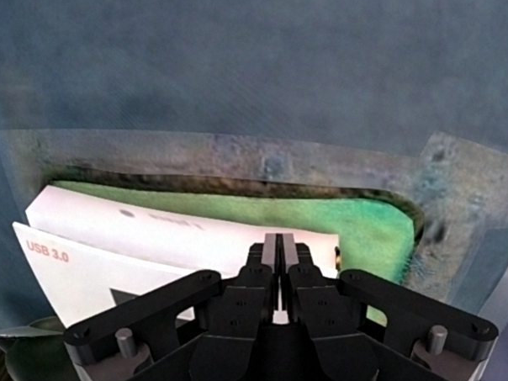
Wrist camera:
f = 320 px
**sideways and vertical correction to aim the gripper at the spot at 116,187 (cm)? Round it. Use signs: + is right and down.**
-10, -3

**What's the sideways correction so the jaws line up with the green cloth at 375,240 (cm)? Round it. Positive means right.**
6

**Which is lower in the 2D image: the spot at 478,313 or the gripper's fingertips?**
the spot at 478,313

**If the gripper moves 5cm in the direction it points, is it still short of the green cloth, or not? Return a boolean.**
false

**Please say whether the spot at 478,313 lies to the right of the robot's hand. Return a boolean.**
true

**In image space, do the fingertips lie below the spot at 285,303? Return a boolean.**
false

